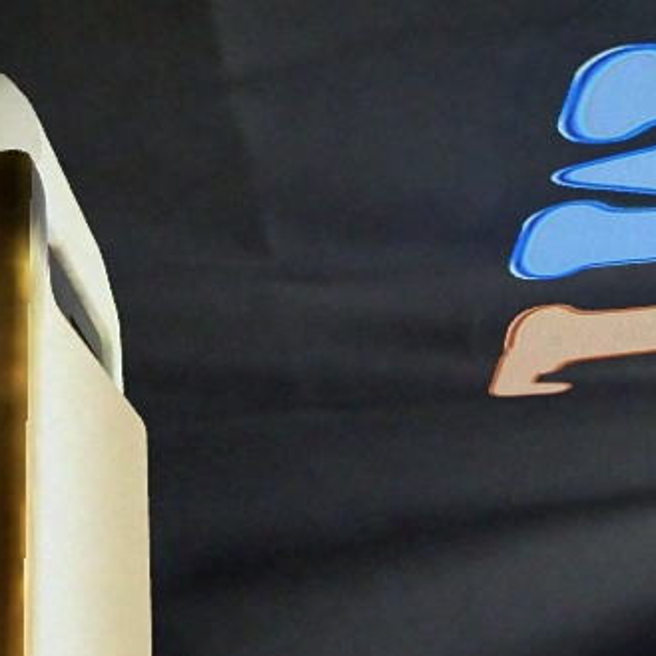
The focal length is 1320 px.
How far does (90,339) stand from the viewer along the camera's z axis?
27.3cm

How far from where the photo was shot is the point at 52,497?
15.9 centimetres

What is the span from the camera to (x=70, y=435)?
0.572 feet

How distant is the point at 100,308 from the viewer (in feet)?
0.89

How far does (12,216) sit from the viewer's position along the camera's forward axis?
0.453 feet

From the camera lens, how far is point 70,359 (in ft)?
0.58

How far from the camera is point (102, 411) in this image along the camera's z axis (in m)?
0.20

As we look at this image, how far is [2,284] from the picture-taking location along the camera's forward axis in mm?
135

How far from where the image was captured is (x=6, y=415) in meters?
0.13
